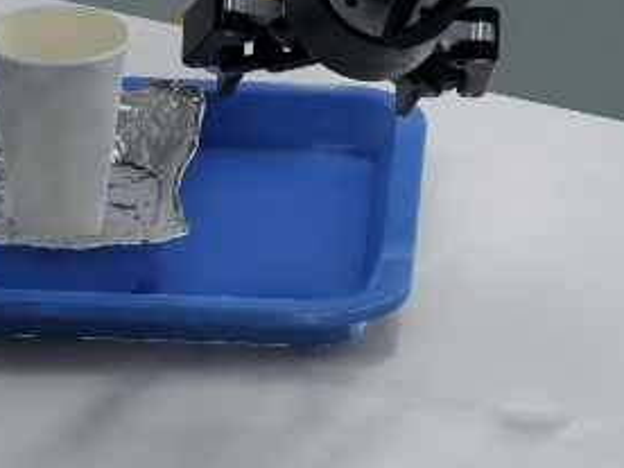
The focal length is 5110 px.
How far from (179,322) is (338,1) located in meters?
0.245

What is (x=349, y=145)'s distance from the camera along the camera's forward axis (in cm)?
278.5

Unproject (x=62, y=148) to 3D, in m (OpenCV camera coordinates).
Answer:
(-0.129, -0.044, 2.634)

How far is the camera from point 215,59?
249.4 cm

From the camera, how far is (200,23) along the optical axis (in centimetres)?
246.4

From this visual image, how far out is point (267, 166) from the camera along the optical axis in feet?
9.091

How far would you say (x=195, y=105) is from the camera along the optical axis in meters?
2.745

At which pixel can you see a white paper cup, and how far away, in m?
(71, 50), 2.680 m

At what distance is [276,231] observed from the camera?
2694mm

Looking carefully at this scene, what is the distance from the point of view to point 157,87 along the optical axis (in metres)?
2.766

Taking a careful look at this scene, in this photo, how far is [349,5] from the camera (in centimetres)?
238.9

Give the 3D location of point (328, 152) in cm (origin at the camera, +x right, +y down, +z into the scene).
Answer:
(0.9, -4.4, 278.6)
